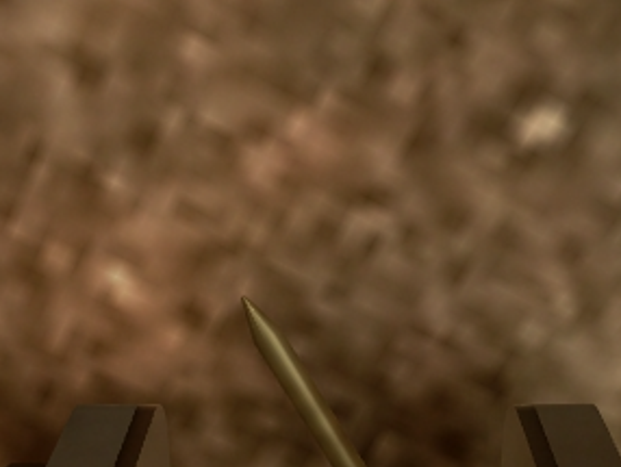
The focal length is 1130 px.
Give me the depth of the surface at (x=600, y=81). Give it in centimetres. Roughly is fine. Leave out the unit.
9
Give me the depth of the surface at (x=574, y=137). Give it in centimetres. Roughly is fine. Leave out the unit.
9
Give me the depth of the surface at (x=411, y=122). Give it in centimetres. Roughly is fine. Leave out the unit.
9
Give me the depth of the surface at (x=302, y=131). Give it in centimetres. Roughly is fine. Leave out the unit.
10
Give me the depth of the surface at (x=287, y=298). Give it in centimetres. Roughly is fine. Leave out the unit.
10
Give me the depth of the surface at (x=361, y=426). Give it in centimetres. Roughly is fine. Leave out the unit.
10
